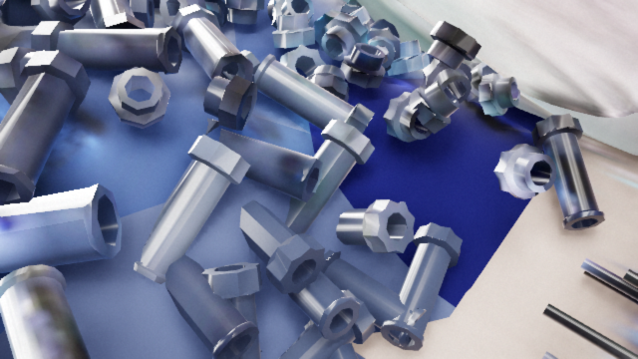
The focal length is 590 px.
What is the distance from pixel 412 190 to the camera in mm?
232

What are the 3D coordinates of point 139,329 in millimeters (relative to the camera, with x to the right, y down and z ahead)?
(-52, 44, 171)

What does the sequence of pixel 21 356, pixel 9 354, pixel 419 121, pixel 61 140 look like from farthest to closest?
pixel 419 121 → pixel 61 140 → pixel 9 354 → pixel 21 356

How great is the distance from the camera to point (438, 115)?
0.21 metres

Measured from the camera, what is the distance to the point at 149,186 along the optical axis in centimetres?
18.3

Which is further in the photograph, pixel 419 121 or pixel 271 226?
pixel 419 121

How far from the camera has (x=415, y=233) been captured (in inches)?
8.97

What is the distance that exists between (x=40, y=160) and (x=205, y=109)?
55 millimetres

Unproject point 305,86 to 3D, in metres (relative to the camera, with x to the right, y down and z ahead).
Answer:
(-0.005, -0.035, 0.219)

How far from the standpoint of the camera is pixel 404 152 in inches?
9.31

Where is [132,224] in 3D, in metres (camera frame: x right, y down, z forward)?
(-0.056, 0.014, 0.177)

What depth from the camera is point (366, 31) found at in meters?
0.24

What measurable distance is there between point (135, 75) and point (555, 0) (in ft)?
0.57

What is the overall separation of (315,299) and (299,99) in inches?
2.96

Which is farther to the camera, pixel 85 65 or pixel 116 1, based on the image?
pixel 116 1

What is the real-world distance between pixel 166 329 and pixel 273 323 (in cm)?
3.5

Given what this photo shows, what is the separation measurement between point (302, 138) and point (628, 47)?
13.7 centimetres

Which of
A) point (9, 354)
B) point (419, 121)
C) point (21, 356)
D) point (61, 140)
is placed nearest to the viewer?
point (21, 356)

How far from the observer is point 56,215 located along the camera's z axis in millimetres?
147

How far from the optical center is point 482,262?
23.3 centimetres

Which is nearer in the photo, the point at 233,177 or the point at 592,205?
the point at 233,177

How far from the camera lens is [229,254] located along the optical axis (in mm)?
190

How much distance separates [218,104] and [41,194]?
0.06 m
